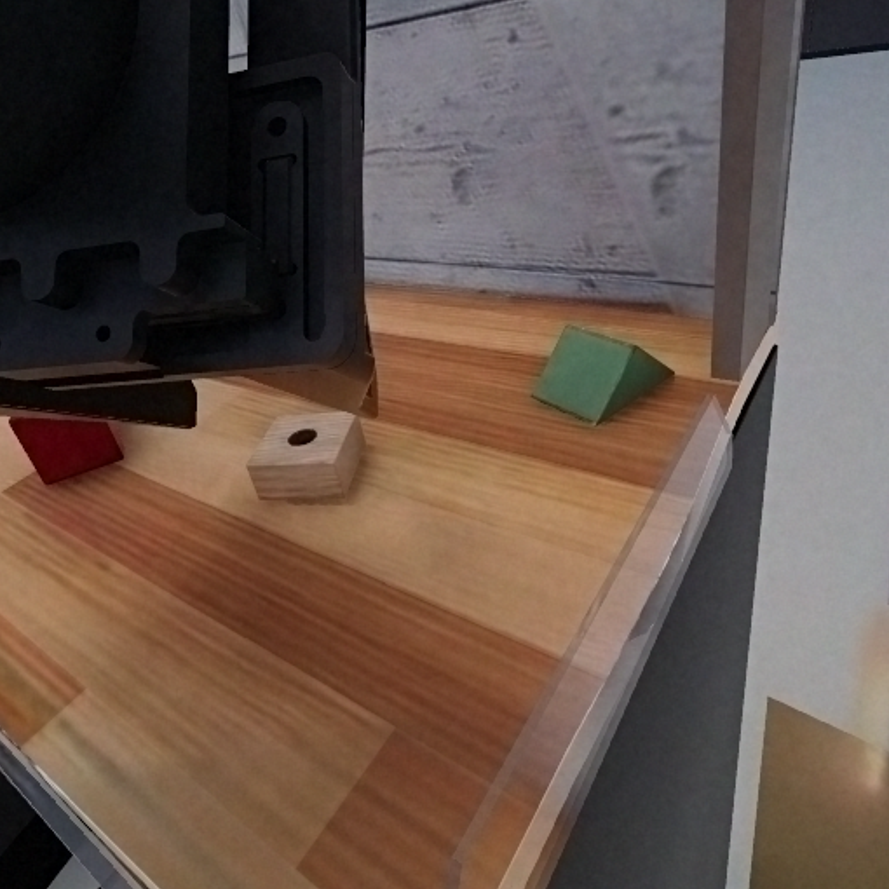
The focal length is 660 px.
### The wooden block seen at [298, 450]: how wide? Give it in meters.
Probably around 0.035 meters.

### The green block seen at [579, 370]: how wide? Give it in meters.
Probably around 0.032 meters.

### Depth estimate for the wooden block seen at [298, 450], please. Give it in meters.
About 0.205 meters from the camera.

